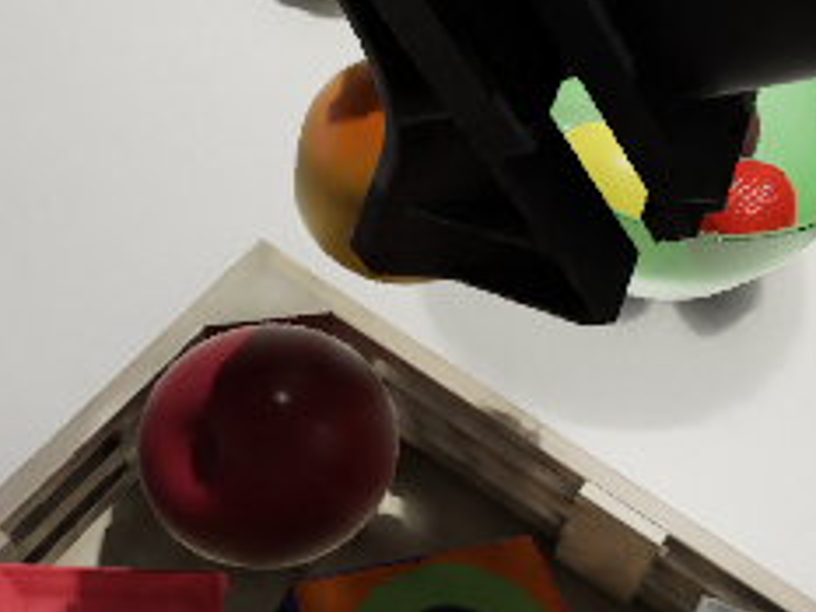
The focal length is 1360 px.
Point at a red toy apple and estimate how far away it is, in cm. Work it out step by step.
Position in the image: (218, 480)
Opposite edges: (137, 447), (398, 447)
Size in the image = 398 − 137 = 261 px
True size ≈ 7.7 cm
Distance from the camera = focal length × true size ÷ size in the image = 1360 × 7.7 ÷ 261 = 40.1 cm
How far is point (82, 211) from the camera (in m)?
0.513
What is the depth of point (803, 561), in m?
0.487
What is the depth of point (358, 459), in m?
0.404
